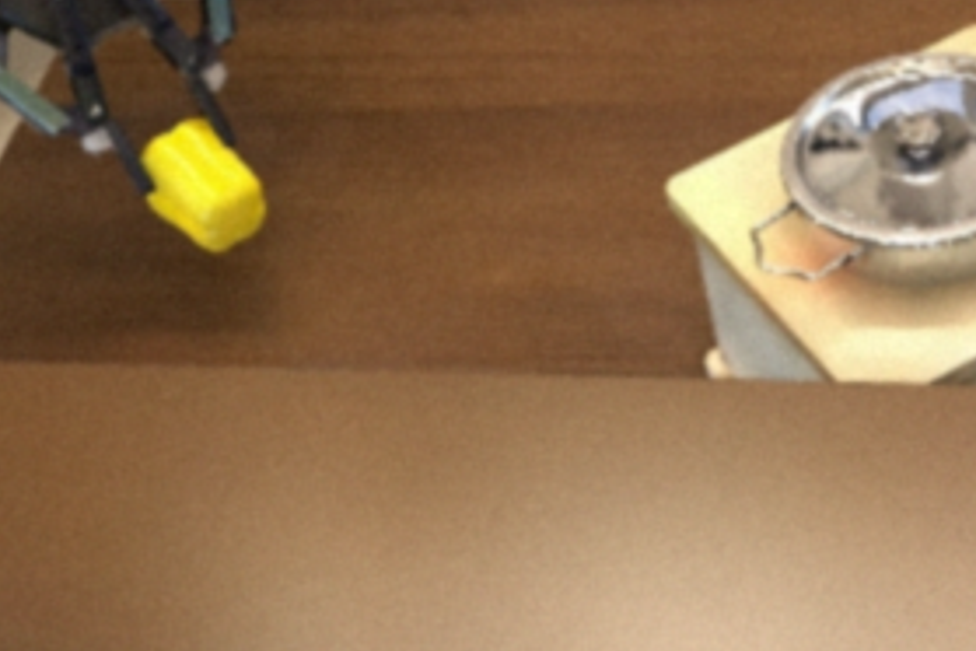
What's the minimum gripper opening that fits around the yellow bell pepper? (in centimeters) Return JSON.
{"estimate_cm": 6.1}
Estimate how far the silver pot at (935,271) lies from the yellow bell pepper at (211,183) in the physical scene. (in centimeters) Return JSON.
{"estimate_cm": 35.7}
